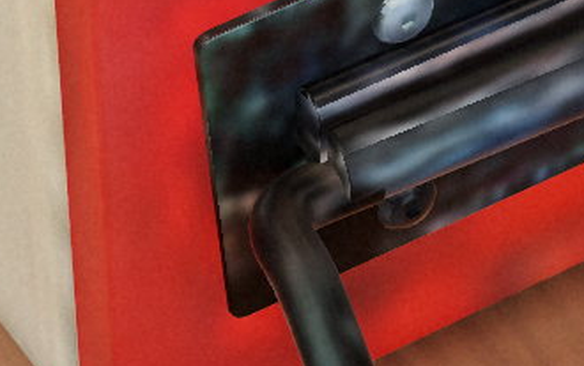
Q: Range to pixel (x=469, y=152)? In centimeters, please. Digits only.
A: 55.6
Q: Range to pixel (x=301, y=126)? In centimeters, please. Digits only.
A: 55.1
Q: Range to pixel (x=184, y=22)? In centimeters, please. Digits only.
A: 53.3
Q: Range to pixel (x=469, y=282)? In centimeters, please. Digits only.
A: 59.1
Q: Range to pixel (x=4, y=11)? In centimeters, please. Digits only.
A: 55.0
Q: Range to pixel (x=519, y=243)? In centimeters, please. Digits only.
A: 59.1
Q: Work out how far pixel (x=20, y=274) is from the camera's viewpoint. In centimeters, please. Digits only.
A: 58.1
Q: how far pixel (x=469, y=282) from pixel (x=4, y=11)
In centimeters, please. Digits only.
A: 7.3
